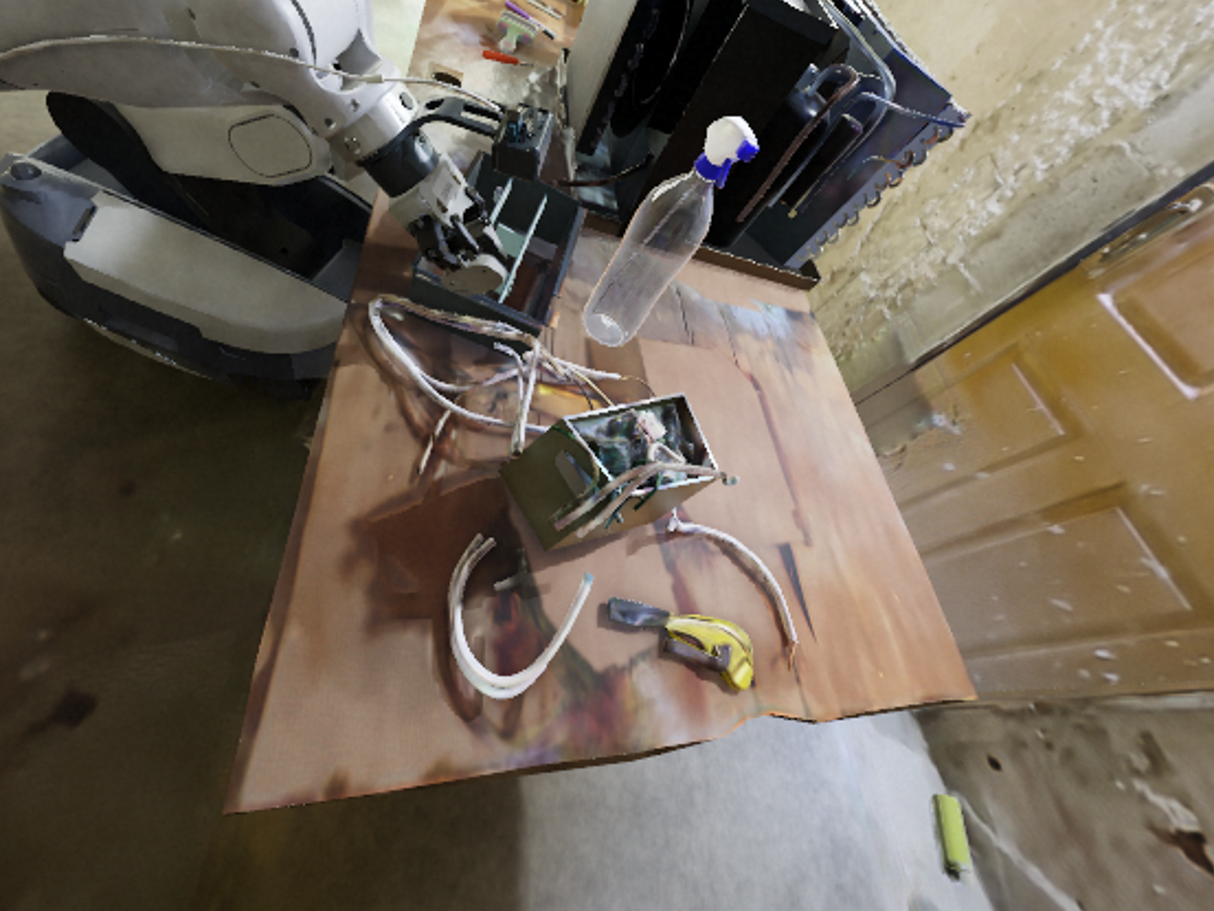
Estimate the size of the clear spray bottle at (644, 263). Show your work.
Physical size ~ 23.1 cm
Opposite edges: (595, 337), (702, 177)
Size in the image = sqrt((702 - 595)**2 + (337 - 177)**2) = 192 px
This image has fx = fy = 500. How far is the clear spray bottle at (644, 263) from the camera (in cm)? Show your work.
Depth = focal length * physical size / size in the image = 500 * 23.1 / 192 = 60.2 cm
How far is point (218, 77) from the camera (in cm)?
35.3
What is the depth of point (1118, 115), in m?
1.16
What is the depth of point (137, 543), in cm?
97.2
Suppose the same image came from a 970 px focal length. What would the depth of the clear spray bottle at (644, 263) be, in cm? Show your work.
Depth = focal length * physical size / size in the image = 970 * 23.1 / 192 = 116.7 cm
